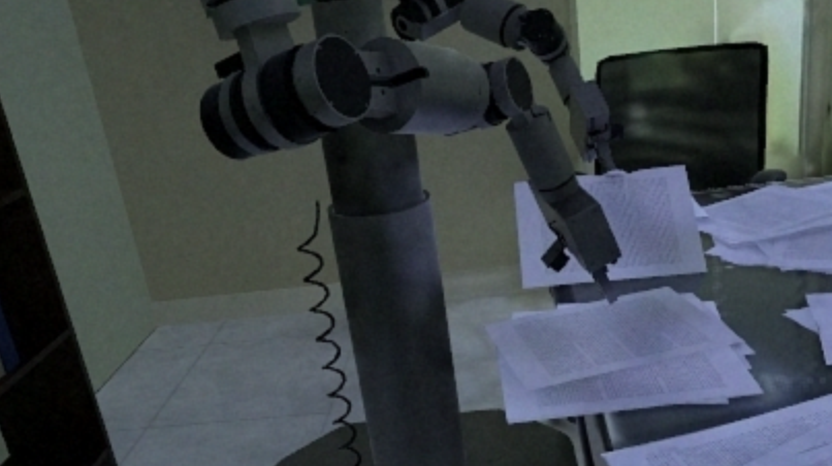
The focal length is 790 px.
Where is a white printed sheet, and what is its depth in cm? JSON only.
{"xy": [605, 345], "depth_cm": 106.0}
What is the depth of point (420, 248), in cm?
117.9
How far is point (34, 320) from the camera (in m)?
2.167
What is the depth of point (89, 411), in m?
2.264
